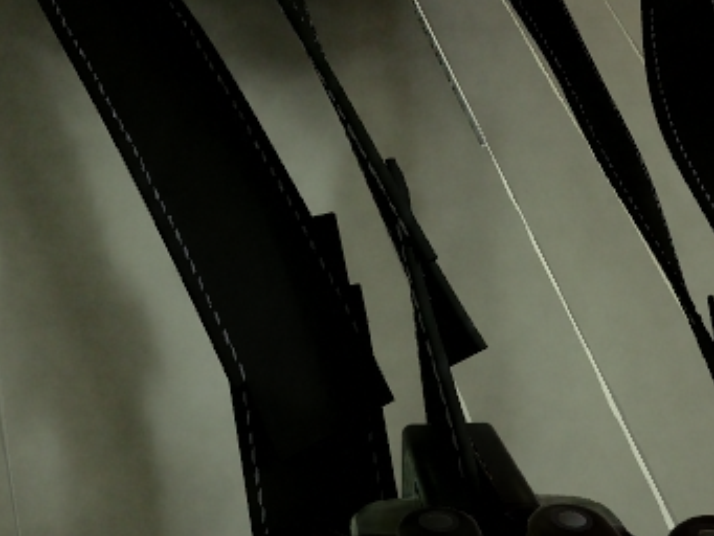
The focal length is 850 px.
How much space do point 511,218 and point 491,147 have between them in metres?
0.043

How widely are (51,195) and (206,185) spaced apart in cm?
13.4

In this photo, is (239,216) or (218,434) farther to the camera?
(218,434)

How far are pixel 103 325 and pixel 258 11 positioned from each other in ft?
0.624

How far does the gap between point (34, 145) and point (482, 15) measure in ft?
0.931

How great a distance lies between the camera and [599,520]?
0.123 m

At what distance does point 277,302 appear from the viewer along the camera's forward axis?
0.560 ft

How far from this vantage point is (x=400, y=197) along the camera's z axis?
0.479 feet

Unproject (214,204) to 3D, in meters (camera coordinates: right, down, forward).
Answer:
(-0.030, -0.013, 0.178)

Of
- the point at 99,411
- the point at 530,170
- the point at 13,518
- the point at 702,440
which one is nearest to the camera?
the point at 13,518

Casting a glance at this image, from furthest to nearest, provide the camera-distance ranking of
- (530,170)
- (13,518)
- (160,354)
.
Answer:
(530,170)
(160,354)
(13,518)

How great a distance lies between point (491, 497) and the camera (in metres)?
0.140

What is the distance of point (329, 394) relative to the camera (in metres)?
0.166

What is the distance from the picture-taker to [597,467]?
1.118 feet

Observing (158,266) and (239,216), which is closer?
(239,216)

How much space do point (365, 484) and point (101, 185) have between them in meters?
0.179

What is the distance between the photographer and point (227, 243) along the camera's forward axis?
0.174 metres

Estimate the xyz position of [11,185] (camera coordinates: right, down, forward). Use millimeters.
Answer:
(-119, -28, 285)

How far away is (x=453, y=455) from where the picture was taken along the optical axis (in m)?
0.146

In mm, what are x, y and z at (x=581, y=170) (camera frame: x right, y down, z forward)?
(116, -51, 448)

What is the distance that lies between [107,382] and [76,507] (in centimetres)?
4.1

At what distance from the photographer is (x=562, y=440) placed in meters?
0.340

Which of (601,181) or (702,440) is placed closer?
(702,440)
